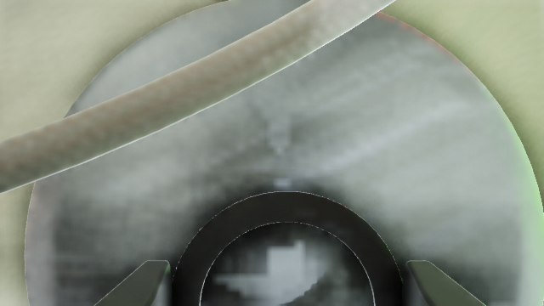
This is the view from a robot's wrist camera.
### The grey cable near (x=297, y=34) from the surface at (x=405, y=282), distance?
a: 5.7 cm b: 1.6 cm c: 2.4 cm d: 3.7 cm
a

### What's the camera depth reading for the black ring gasket near (x=201, y=263)?
a: 11.9 cm b: 29.2 cm c: 7.6 cm d: 18.6 cm
a

### Who's closer to the camera, the surface at (x=405, y=282) or the grey cable near (x=297, y=34)?
a: the grey cable near (x=297, y=34) b: the surface at (x=405, y=282)
a

### Judging from the image, how far is the black ring gasket near (x=201, y=263) from the surface at (x=437, y=294)?
a: 4.3 cm b: 11.4 cm c: 2.6 cm d: 7.0 cm
a

### Find the distance between the surface at (x=129, y=247) and the surface at (x=214, y=125).
a: 4.9 cm b: 3.2 cm
b

### So how far away from us is the surface at (x=129, y=247) in this picture?
a: 4.6 cm b: 13.9 cm c: 8.0 cm
b

